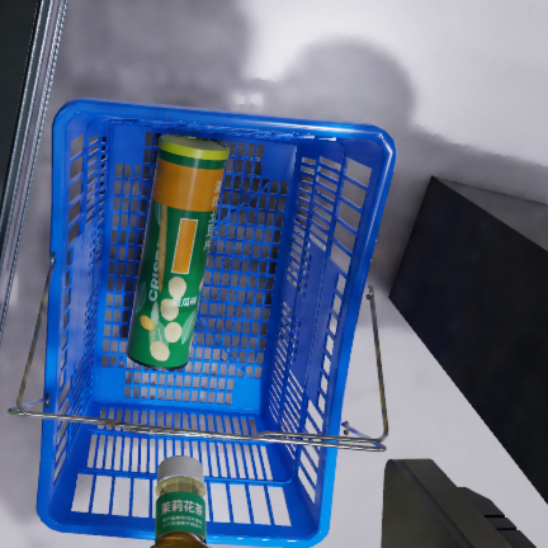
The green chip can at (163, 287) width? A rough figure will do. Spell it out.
seven centimetres
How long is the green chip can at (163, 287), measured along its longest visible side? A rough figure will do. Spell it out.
twenty-two centimetres
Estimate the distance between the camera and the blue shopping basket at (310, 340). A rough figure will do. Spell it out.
eighty-one centimetres
